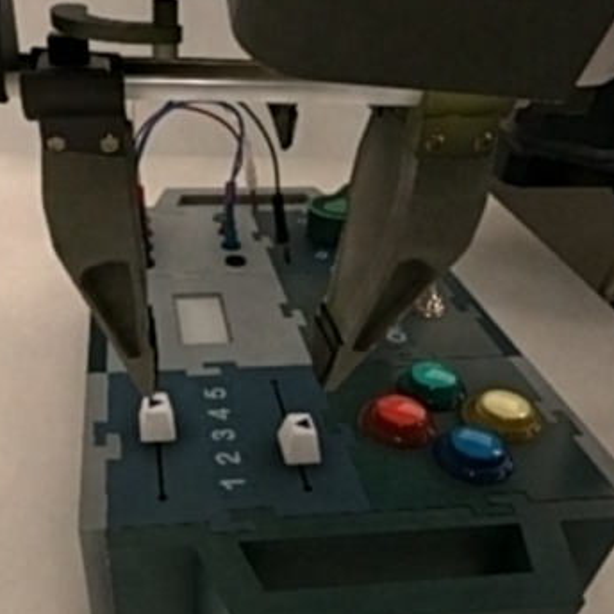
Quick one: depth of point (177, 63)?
Roughly 0.179 metres
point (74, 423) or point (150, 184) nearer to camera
Point (74, 423)
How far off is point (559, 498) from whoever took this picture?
Roughly 0.266 metres
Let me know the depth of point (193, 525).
Roughly 0.228 metres
